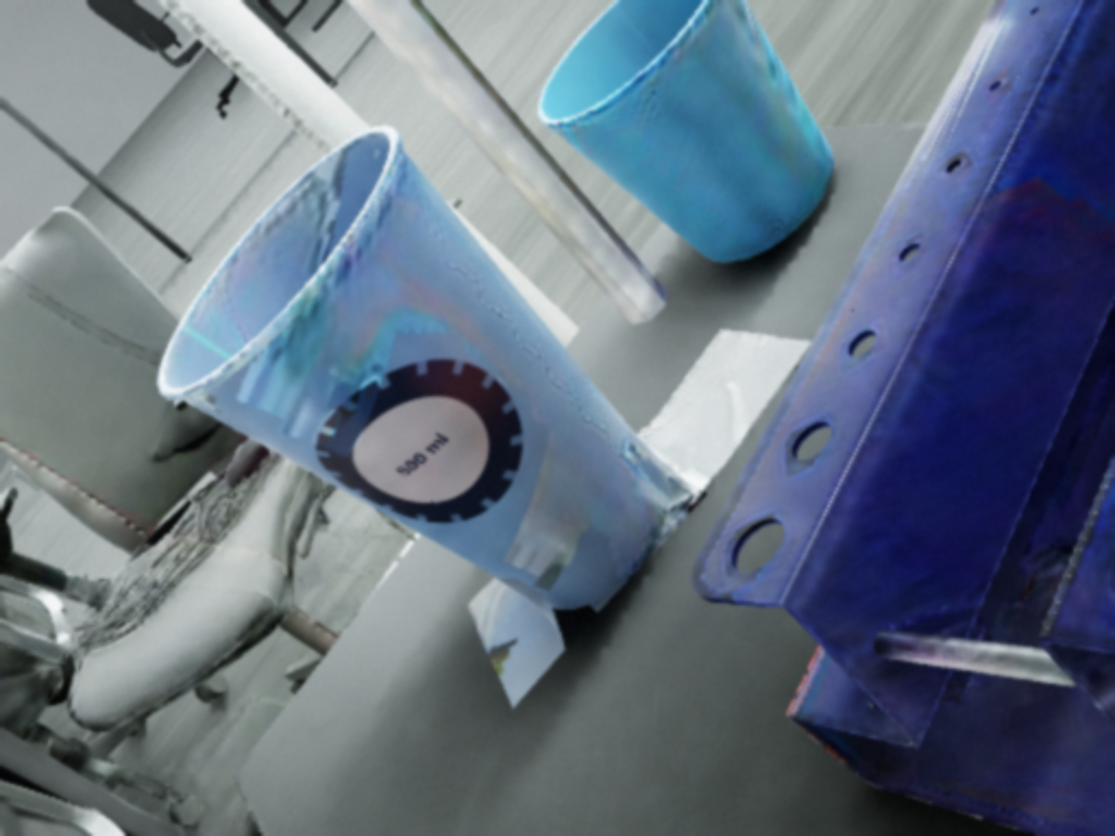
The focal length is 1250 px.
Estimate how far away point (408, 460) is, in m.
0.321
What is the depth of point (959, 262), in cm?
21.9
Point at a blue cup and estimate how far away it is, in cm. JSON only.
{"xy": [412, 386], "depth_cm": 31.0}
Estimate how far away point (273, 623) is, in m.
1.893
